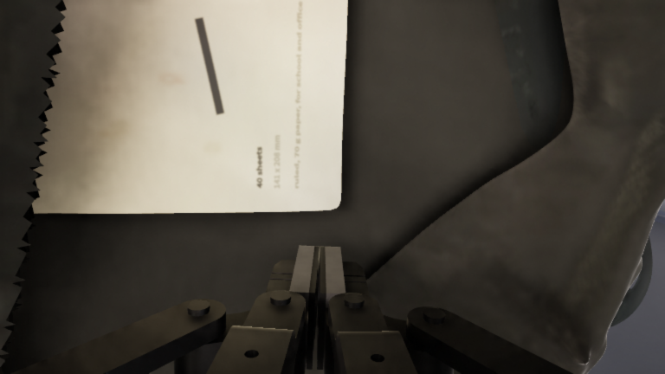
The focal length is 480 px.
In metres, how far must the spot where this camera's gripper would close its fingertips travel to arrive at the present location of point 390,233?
0.046

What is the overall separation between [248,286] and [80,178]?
6.9cm

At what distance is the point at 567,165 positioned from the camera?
7.08 inches

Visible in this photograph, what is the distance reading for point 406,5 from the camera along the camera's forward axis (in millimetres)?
175

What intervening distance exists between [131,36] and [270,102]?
1.86 inches

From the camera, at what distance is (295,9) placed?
159 millimetres

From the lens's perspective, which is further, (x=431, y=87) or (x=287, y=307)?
(x=431, y=87)

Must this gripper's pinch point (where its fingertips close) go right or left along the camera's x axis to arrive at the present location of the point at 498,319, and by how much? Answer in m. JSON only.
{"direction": "right", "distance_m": 0.067}

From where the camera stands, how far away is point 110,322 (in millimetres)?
174

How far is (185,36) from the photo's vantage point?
0.504 feet

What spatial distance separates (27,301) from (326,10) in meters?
0.142

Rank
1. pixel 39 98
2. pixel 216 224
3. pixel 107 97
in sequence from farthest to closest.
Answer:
pixel 216 224, pixel 107 97, pixel 39 98

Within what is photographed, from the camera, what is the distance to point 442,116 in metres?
0.186

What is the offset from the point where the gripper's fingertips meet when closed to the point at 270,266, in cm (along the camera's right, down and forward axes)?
(-1.9, 0.0, 3.0)

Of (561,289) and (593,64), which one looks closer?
(593,64)

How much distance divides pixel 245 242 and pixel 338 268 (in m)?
0.054

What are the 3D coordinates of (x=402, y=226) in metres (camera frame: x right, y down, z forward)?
(0.027, 0.016, 0.191)

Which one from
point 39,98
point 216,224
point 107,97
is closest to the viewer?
point 39,98

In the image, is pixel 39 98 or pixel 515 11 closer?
pixel 39 98

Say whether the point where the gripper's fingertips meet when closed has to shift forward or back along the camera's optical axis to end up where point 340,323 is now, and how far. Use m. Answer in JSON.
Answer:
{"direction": "back", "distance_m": 0.048}

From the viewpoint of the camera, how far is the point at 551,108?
19.5 centimetres

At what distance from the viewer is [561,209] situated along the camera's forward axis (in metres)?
0.182

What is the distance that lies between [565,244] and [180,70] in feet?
0.497

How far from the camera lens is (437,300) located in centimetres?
18.6

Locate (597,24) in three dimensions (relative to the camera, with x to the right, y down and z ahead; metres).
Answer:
(0.089, -0.054, 0.162)

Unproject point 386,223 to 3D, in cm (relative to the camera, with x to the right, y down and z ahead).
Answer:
(2.1, 1.4, 18.9)

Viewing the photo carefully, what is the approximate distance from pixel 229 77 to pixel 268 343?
0.321 ft
